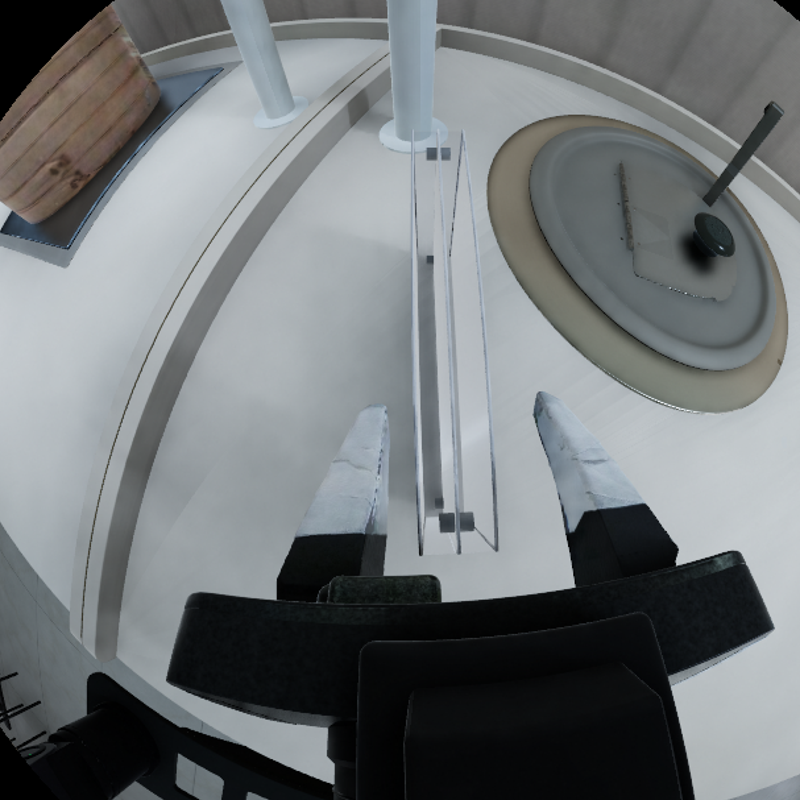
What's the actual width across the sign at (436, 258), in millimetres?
I'd put it at 22 millimetres.
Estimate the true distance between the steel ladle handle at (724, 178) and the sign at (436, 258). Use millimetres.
Close to 324 millimetres.
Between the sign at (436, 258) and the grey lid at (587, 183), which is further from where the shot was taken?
The grey lid is deeper.
